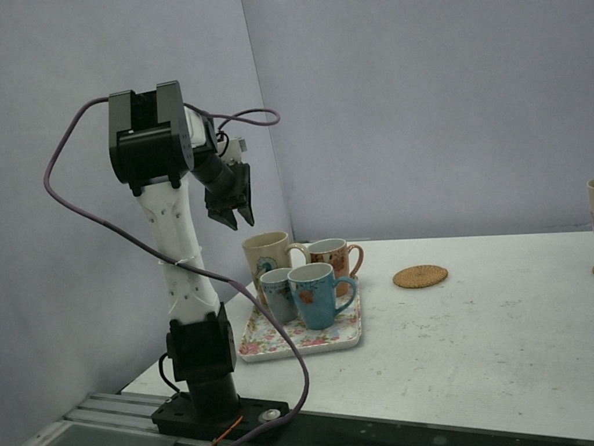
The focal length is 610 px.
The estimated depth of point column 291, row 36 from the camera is 1.5 m.
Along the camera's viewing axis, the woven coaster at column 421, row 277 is 1.2 m out.
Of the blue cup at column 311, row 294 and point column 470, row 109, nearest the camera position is the blue cup at column 311, row 294.
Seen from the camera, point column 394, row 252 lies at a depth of 1.4 m.
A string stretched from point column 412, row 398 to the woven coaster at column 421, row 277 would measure 0.4 m.
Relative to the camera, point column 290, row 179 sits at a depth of 1.6 m.
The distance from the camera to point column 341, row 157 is 1.5 m.
